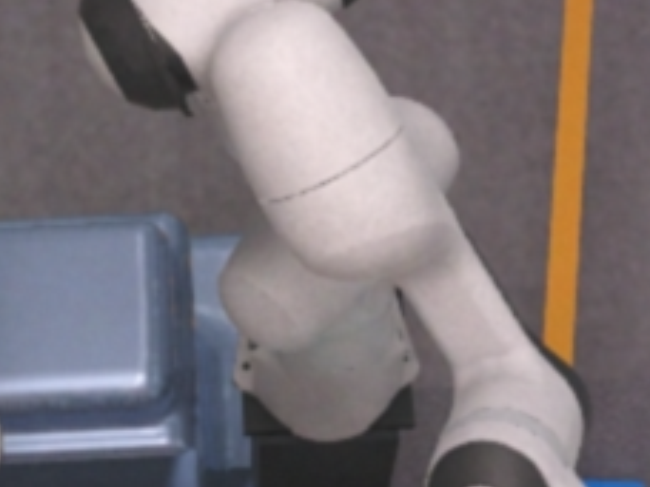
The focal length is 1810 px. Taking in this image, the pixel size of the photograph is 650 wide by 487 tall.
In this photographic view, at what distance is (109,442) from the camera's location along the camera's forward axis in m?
1.843

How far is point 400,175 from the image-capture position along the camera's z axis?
1182mm

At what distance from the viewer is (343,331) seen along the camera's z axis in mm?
1573

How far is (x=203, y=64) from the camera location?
47.30 inches

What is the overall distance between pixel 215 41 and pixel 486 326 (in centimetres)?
29.7

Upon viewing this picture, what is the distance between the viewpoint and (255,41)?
1.156m

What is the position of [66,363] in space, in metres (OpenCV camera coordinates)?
(-0.258, 0.120, 1.799)

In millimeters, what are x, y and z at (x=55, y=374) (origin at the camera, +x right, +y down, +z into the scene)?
(-269, 131, 1793)

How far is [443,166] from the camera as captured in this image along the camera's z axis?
1534 mm

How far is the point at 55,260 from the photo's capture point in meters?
1.851

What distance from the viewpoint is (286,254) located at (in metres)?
1.461

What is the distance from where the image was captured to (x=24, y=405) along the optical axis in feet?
5.885

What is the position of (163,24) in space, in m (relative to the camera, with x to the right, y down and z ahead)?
(-0.108, -0.147, 1.207)

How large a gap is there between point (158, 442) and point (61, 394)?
0.392ft

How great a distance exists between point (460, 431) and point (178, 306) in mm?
702

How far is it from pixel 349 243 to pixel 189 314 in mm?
768

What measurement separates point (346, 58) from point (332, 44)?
13mm
